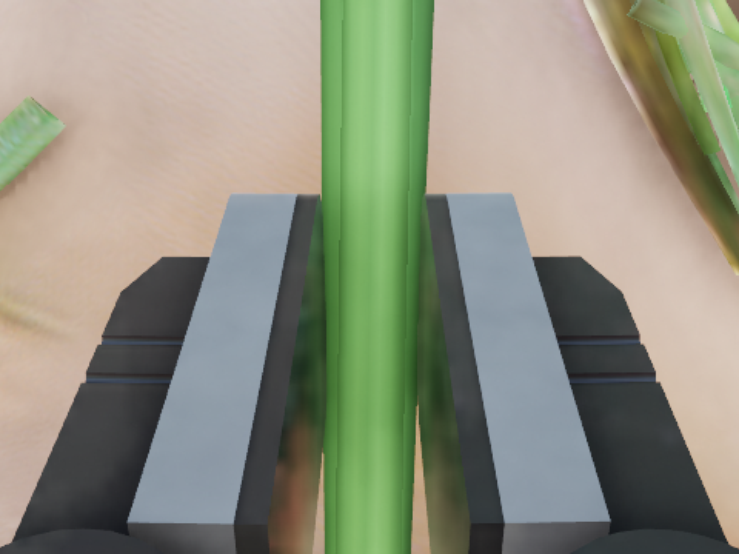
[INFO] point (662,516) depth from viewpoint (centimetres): 5
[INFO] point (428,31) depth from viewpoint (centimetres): 8
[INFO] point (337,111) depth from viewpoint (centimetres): 8
